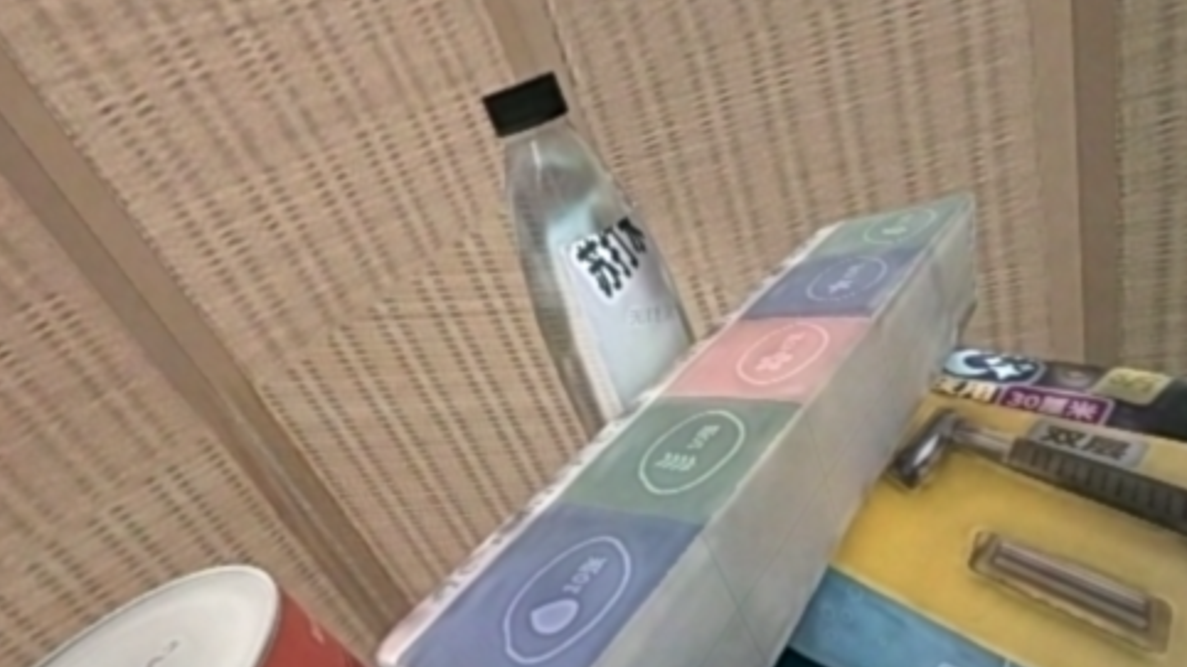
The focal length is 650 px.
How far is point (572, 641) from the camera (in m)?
0.14
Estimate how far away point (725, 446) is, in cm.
18.0
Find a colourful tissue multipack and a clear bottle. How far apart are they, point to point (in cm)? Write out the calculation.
Colourful tissue multipack: at (735, 456), depth: about 17.5 cm
Clear bottle: at (624, 340), depth: about 26.4 cm
Offset in the image plane: about 4.7 cm
Depth offset = 26.4 - 17.5 = 8.9 cm
Distance = sqrt(offset in the image plane^2 + depth offset^2) = sqrt(4.7^2 + 8.9^2) = 10.1 cm
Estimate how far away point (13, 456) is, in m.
0.67
